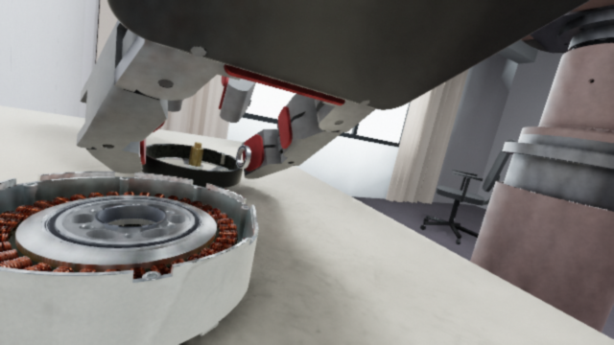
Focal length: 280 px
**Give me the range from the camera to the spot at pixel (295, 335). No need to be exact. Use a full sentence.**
The spot at pixel (295, 335) sits 10 cm from the camera.

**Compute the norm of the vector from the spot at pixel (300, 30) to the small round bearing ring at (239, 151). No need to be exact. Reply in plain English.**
Straight-line distance, the spot at pixel (300, 30) to the small round bearing ring at (239, 151): 17 cm.

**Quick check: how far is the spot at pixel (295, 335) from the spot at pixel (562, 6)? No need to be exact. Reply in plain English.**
Straight-line distance, the spot at pixel (295, 335) to the spot at pixel (562, 6): 16 cm.

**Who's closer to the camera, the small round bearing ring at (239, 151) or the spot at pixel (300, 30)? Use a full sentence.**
Of the small round bearing ring at (239, 151) and the spot at pixel (300, 30), the camera is closer to the spot at pixel (300, 30).

